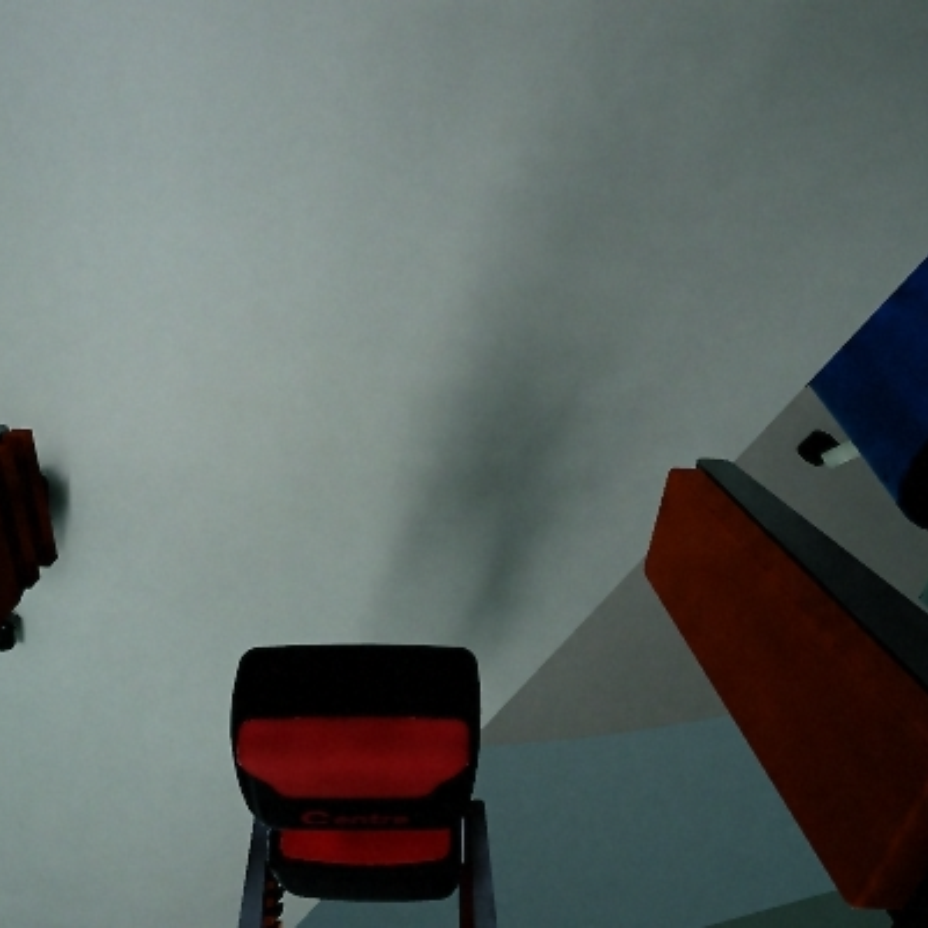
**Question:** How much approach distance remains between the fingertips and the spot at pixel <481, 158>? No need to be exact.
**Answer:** 13 centimeters.

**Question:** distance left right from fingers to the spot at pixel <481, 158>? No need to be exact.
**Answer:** 3 centimeters right.

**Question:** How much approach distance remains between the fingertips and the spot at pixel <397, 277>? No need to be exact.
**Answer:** 14 centimeters.

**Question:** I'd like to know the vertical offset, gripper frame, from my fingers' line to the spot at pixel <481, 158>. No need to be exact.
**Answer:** 4 centimeters up.

